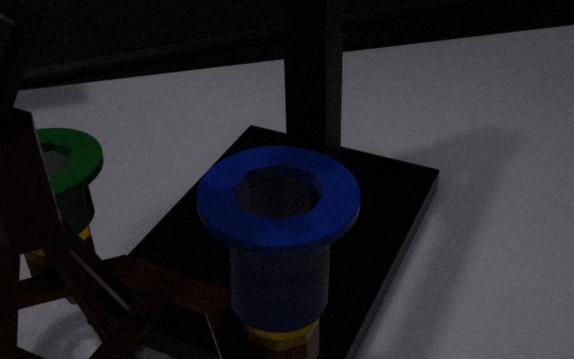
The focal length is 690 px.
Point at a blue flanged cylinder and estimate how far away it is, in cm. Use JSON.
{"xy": [279, 235], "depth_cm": 17.0}
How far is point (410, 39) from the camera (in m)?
0.988
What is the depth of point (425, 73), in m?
0.464
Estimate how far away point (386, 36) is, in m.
0.972
